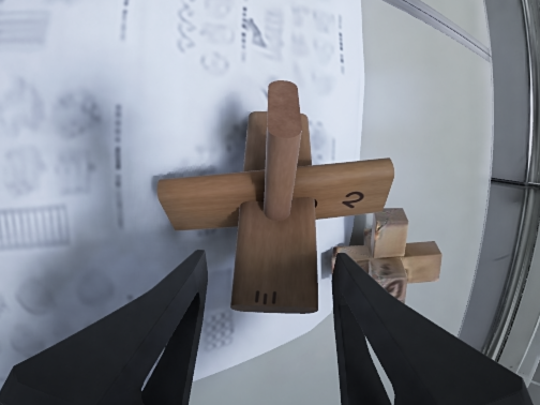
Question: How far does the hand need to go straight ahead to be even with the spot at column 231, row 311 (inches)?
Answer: 1.1in ahead.

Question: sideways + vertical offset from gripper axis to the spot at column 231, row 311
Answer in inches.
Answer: It's 0.7in left and 2.5in down in the gripper's frame.

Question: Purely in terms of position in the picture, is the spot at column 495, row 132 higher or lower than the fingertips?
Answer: The spot at column 495, row 132 is higher in the picture.

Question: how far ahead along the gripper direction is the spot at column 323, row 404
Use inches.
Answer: 1.2in in the pointing direction.

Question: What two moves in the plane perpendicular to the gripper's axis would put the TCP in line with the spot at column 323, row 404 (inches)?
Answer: The sideways and vertical offset from the gripper's axis to the spot at column 323, row 404 is 2.2in right and 8.2in down.

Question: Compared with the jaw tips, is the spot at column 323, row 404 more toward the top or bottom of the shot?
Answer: The spot at column 323, row 404 is closer to the bottom edge than the jaw tips.

